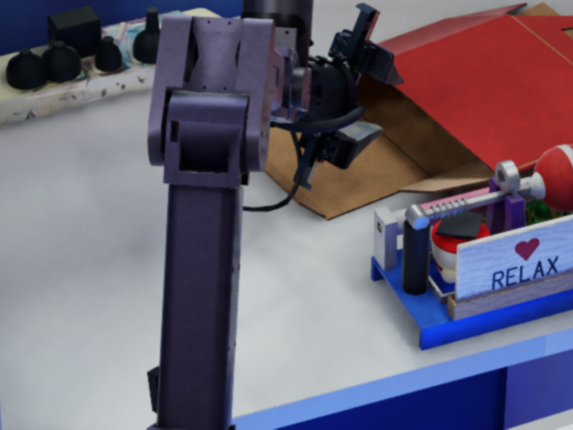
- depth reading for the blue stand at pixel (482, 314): 2.4 m
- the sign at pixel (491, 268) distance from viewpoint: 2.4 m
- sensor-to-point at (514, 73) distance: 2.6 m
